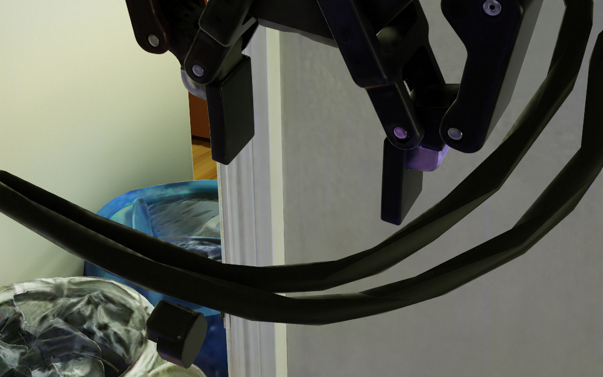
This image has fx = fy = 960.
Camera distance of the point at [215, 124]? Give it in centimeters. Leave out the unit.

35.0

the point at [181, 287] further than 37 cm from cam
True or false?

false

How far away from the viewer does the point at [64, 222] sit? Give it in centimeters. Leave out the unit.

17.9

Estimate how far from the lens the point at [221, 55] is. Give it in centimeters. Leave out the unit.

32.3

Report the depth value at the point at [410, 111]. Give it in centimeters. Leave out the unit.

29.9

